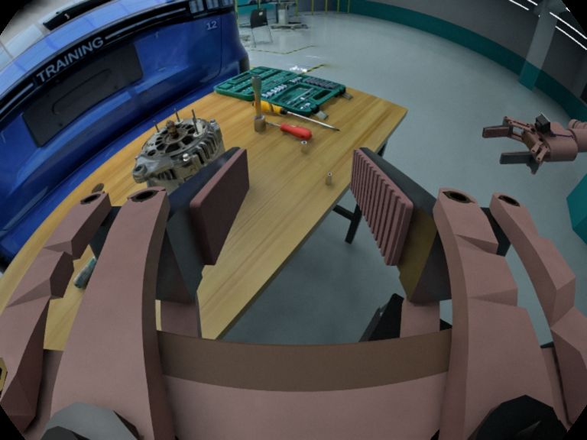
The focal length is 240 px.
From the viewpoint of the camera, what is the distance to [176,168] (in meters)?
0.307

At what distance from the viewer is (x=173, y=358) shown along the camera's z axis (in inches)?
0.75

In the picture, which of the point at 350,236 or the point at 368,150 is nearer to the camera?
the point at 368,150

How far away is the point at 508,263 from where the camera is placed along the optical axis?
3.796 feet

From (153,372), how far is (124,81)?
3.044 ft

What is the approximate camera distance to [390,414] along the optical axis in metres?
0.014

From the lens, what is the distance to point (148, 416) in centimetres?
1.0

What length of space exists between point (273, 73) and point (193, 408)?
94.5 centimetres

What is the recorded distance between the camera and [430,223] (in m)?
0.044

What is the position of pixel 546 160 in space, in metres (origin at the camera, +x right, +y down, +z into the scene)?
(0.434, -0.103, 0.235)

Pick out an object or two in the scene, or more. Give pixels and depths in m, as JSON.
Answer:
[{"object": "red handled screwdriver", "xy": [299, 131], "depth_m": 0.519}, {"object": "yellow handled screwdriver", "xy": [264, 105], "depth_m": 0.600}]

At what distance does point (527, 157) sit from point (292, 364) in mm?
452

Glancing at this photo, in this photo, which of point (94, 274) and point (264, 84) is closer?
point (94, 274)

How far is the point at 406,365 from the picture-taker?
1.8 cm

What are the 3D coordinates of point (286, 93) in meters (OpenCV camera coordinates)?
(-0.023, -0.396, 0.676)

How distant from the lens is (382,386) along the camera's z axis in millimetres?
17

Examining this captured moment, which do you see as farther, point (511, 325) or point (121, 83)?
point (121, 83)

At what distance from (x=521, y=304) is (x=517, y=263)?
1.023 feet
